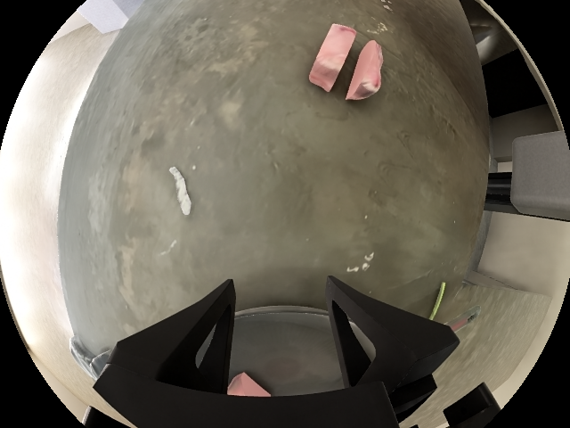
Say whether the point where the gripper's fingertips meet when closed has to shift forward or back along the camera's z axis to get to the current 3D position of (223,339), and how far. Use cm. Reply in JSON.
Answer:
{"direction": "back", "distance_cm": 2.8}

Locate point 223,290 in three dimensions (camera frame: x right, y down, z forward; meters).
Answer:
(-0.029, 0.036, 0.087)

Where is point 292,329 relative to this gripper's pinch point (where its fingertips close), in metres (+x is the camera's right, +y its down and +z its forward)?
(0.011, 0.094, 0.099)

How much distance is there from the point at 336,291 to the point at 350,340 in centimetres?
2.7

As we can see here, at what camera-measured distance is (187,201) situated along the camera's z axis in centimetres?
19.6

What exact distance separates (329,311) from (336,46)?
0.742ft

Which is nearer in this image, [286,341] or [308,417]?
[308,417]

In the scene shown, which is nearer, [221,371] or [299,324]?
[221,371]

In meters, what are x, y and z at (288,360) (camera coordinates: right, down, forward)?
(0.004, 0.192, 0.215)

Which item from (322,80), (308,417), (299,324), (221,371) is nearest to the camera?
(308,417)

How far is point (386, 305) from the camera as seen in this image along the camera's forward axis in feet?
0.205

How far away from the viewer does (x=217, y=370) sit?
70mm

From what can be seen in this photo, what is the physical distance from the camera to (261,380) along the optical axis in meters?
0.218

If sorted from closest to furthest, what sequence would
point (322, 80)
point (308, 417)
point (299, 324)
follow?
point (308, 417) → point (322, 80) → point (299, 324)

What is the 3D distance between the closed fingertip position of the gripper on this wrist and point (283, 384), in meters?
0.237

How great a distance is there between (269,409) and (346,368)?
65 millimetres

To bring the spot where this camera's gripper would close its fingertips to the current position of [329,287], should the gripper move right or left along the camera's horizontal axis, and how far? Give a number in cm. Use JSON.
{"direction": "right", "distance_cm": 2.7}

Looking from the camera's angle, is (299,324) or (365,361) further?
(299,324)

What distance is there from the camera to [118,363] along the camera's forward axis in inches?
1.07

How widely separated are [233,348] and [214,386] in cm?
17.4

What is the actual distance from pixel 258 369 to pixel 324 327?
112 mm

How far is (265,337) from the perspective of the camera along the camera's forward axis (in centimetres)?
20.9

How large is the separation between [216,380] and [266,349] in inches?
6.78

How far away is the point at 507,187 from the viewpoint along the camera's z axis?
0.306 metres

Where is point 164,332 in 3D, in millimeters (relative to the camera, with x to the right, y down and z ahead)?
(-36, 35, 46)

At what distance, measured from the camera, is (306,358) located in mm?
217

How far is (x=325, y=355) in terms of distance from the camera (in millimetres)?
218
